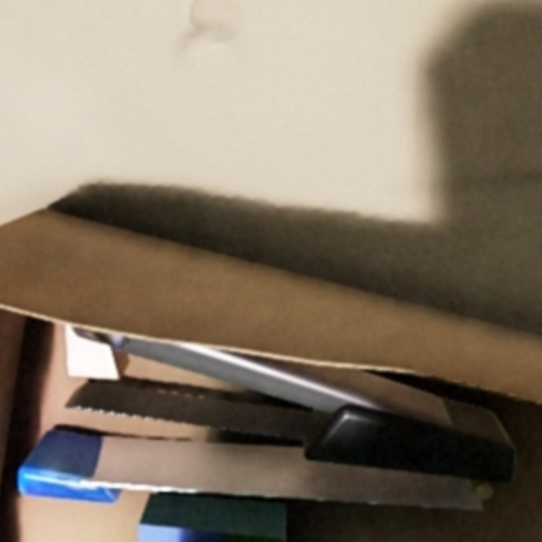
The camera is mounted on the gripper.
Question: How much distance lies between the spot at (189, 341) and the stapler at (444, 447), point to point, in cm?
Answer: 7.6

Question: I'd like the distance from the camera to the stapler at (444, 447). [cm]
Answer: 14.7

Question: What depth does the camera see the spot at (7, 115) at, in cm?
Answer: 15.3

